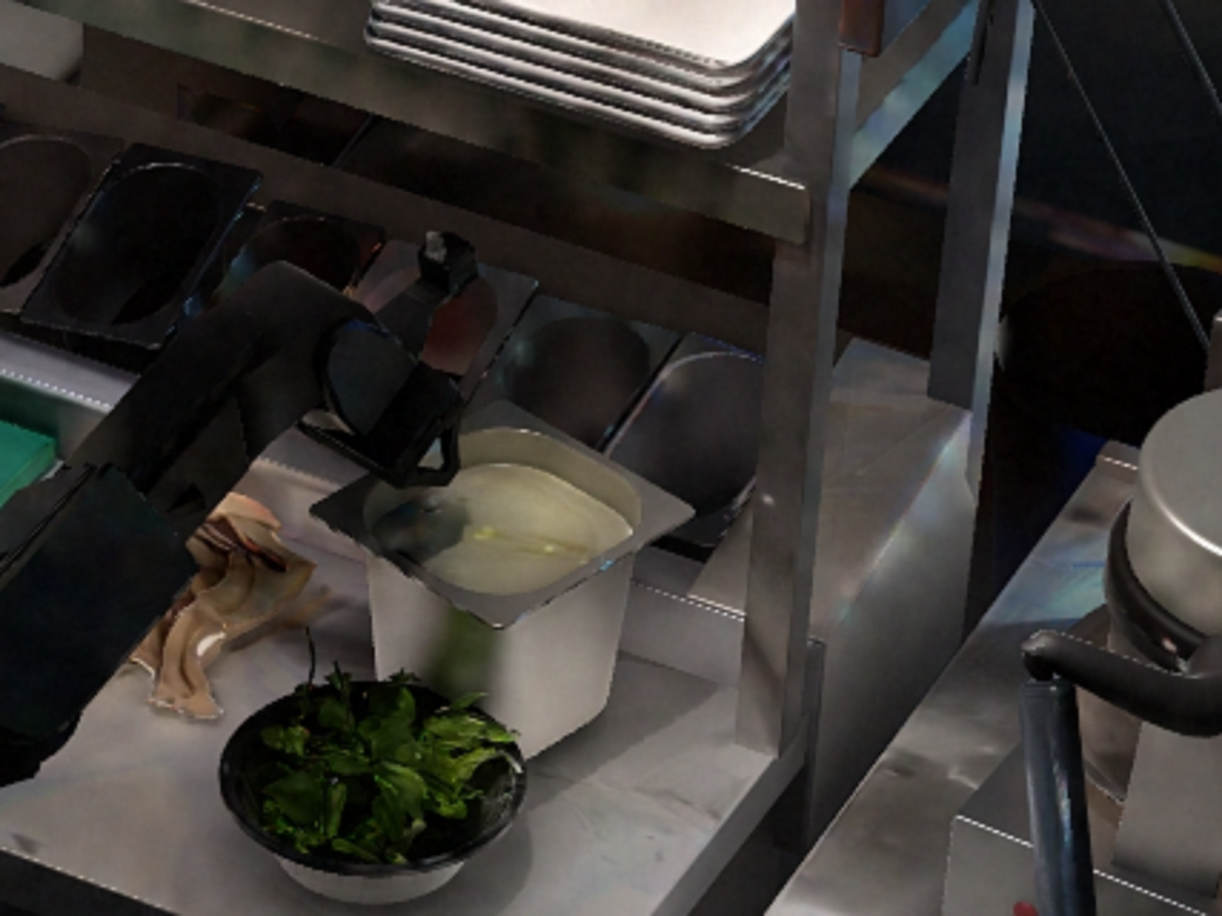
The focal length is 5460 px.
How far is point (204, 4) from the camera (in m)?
3.151
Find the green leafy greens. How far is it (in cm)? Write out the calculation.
Position in the image: (353, 843)
Endpoints: (271, 727), (463, 798)
Apparent size = √((463 − 271)² + (798 − 727)²) = 205 px
True size ≈ 12.1 cm
Distance = focal length × true size / apparent size = 5460 × 12.1 / 205 = 322.3 cm
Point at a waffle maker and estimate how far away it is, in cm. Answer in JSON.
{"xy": [1209, 768], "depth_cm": 298.1}
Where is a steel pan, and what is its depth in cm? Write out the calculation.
Position in the image: (553, 582)
Endpoints: (345, 486), (617, 636)
Apparent size = √((617 − 345)² + (636 − 486)²) = 311 px
True size ≈ 18.5 cm
Distance = focal length × true size / apparent size = 5460 × 18.5 / 311 = 324.8 cm
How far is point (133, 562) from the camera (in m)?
2.919
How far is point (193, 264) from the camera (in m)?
3.495
